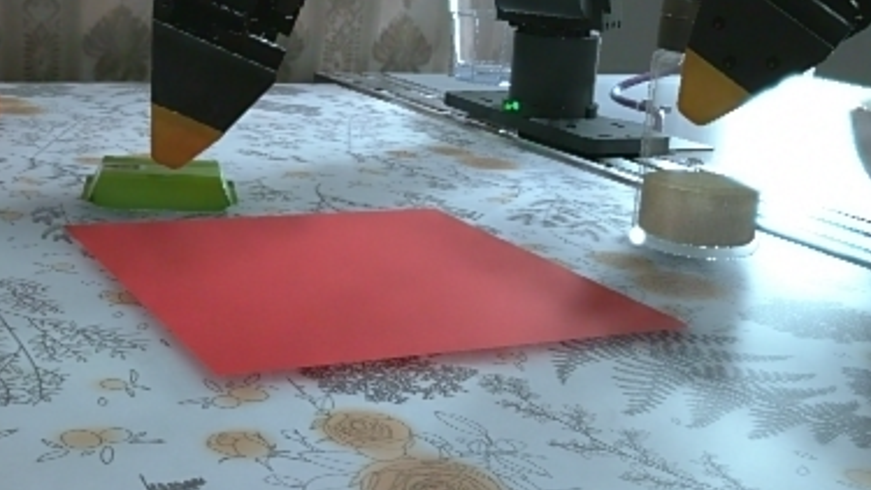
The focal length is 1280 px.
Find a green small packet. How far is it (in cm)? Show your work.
Position in the image: (112, 175)
Edges: (86, 180), (234, 188)
Span in pixels = √((234 - 86)² + (188 - 180)²) = 148 px
Actual span ≈ 7.7 cm
Distance = focal length × actual span / span in pixels = 1280 × 7.7 / 148 = 66.6 cm
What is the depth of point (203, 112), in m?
0.573
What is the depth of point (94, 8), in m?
1.109
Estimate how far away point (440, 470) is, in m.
0.356
